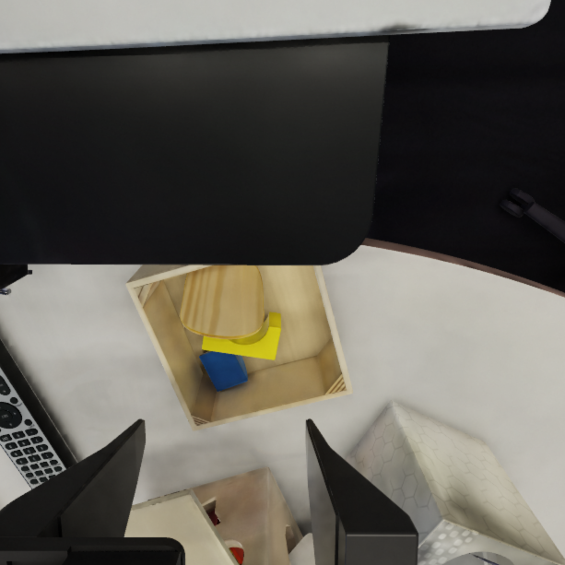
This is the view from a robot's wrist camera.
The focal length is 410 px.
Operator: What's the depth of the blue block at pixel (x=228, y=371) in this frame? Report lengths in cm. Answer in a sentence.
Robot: The camera sees the blue block at pixel (x=228, y=371) at a depth of 34.8 cm.
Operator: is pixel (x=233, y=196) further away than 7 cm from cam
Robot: Yes.
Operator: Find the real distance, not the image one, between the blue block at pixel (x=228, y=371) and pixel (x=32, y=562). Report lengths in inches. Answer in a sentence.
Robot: The 3D distance between the blue block at pixel (x=228, y=371) and pixel (x=32, y=562) comes to 9.7 in.
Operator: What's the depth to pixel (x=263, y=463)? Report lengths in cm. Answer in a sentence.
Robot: Pixel (x=263, y=463) has a depth from the camera of 41.2 cm.
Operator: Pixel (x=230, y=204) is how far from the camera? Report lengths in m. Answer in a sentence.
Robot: The distance between the lens and pixel (x=230, y=204) is 0.170 m.
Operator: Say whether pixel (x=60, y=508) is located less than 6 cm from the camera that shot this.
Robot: No.
